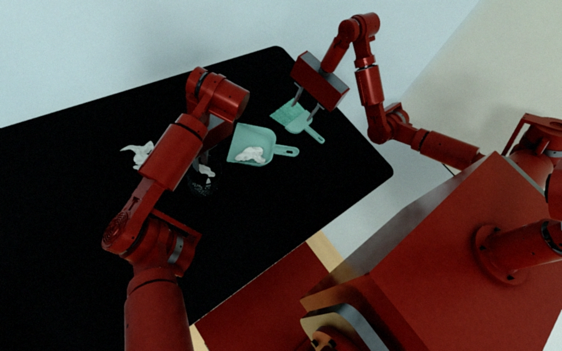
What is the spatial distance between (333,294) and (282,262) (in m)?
0.931

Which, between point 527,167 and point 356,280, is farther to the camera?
point 527,167

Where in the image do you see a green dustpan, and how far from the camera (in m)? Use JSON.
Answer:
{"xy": [249, 137], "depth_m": 0.961}

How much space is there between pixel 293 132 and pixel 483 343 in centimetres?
80.8

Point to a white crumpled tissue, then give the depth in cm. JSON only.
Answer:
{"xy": [246, 155], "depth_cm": 91.0}

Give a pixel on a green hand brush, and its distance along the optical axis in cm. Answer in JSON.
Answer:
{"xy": [279, 117], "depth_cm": 102.9}

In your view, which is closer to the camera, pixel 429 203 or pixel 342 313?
pixel 342 313

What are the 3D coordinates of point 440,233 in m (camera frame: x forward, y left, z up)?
(0.336, -0.182, -0.067)

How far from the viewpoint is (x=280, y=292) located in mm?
1211

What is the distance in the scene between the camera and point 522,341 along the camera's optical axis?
29.8cm

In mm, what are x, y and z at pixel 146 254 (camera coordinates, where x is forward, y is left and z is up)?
(419, 191, -112)

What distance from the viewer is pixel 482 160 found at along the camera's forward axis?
432mm

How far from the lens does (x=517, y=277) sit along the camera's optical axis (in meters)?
0.326

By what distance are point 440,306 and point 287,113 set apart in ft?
2.755

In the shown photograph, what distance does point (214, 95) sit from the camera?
1.573 feet

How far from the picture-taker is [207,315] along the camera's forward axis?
1105mm

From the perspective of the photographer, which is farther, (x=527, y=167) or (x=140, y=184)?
(x=527, y=167)

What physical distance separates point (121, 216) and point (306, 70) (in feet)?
1.967

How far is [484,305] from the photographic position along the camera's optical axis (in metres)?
0.307

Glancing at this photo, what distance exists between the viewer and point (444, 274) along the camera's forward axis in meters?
0.312
